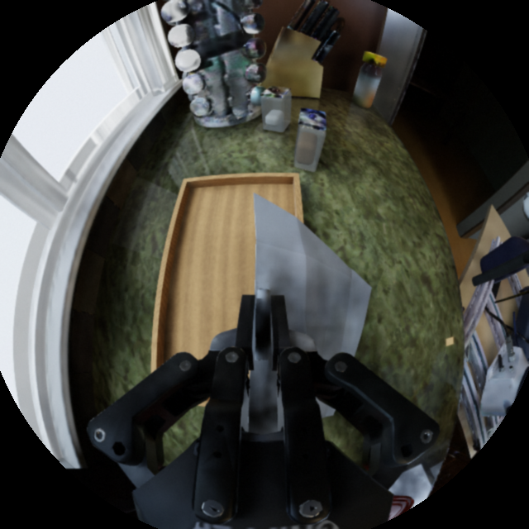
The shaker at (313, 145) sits 248 mm from the gripper's fingertips.
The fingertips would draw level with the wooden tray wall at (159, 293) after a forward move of 81 mm.
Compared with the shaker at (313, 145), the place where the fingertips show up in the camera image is lower.
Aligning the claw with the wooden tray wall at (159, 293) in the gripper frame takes 127 mm left and 59 mm down.
